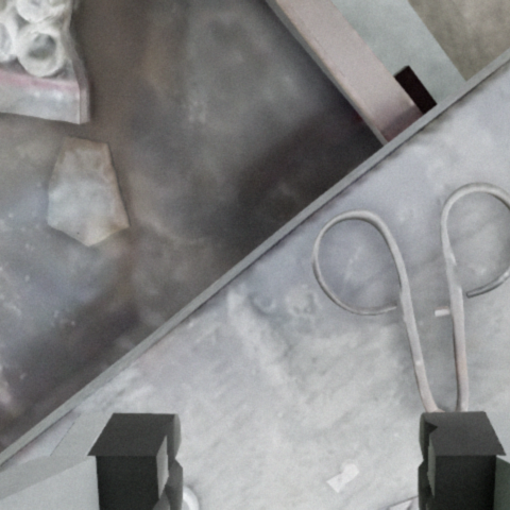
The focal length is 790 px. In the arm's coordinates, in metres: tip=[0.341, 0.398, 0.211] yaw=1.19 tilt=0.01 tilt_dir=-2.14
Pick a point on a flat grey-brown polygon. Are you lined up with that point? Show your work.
Flat grey-brown polygon: at (74, 191)
Spot straight below the gripper: (316, 259)
Error right in the picture ~ -0.113 m
Error up in the picture ~ 0.006 m
Picture right, in the arm's axes = (cos(yaw), sin(yaw)) = (cos(1.19), sin(1.19)) = (0.372, 0.928)
Picture up, in the arm's axes = (-sin(yaw), cos(yaw)) = (-0.928, 0.372)
Move = error right * picture right + error up * picture up = -0.113 * (0.372, 0.928) + 0.006 * (-0.928, 0.372) = (-0.048, -0.103) m
New position = tip + move = (0.341, 0.398) + (-0.048, -0.103) = (0.293, 0.295) m
Distance to move = sqrt((-0.048)**2 + (-0.103)**2) = 0.114 m
Lined up (within 0.02 m)? 0.114 >= 0.02, so no
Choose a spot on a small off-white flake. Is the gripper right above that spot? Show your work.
Small off-white flake: at (337, 481)
Spot straight below the gripper: (316, 259)
Error right in the picture ~ 0.008 m
Error up in the picture ~ -0.082 m
Picture right, in the arm's axes = (cos(yaw), sin(yaw)) = (cos(1.19), sin(1.19)) = (0.372, 0.928)
Picture up, in the arm's axes = (-sin(yaw), cos(yaw)) = (-0.928, 0.372)
Move = error right * picture right + error up * picture up = 0.008 * (0.372, 0.928) + (-0.082) * (-0.928, 0.372) = (0.079, -0.023) m
New position = tip + move = (0.341, 0.398) + (0.079, -0.023) = (0.420, 0.375) m
Distance to move = sqrt(0.079**2 + (-0.023)**2) = 0.082 m
Lined up (within 0.02 m)? 0.082 >= 0.02, so no
